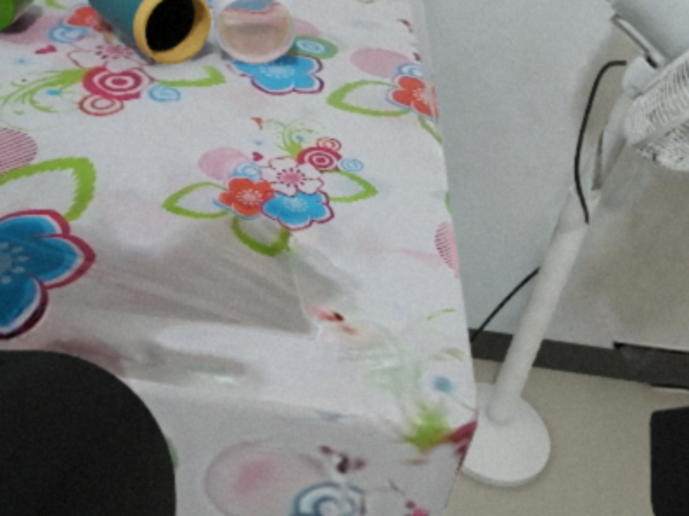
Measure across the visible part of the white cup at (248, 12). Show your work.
True size ≈ 6.4 cm
Opposite edges: (213, 16), (294, 9)
Size in pixels = √((294 - 213)² + (16 - 9)²) = 81 px
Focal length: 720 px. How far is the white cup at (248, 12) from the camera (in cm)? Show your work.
Depth = focal length × true size / size in pixels = 720 × 6.4 / 81 = 56.9 cm
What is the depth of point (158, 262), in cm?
37.2
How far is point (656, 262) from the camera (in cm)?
124.8
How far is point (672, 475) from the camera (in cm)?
9.6
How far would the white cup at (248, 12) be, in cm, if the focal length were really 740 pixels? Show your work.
Depth = focal length × true size / size in pixels = 740 × 6.4 / 81 = 58.5 cm
